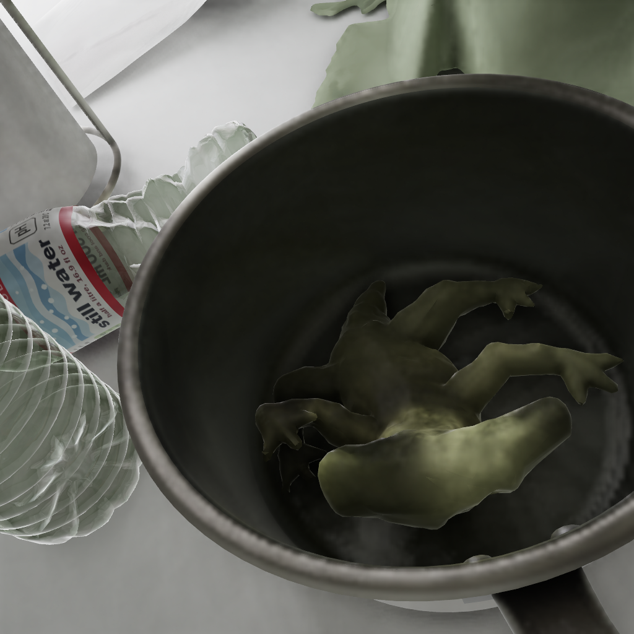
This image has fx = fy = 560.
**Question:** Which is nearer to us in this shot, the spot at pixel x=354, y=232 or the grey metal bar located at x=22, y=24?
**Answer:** the spot at pixel x=354, y=232

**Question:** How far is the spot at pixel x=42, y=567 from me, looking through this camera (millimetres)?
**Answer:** 211 millimeters

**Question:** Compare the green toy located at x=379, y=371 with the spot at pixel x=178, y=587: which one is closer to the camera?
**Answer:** the green toy located at x=379, y=371

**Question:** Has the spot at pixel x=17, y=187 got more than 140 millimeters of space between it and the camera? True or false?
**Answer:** true

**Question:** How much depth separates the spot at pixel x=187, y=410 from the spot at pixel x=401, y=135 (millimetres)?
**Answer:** 30 millimeters

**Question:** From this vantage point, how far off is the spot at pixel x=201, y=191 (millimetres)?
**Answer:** 178 millimeters

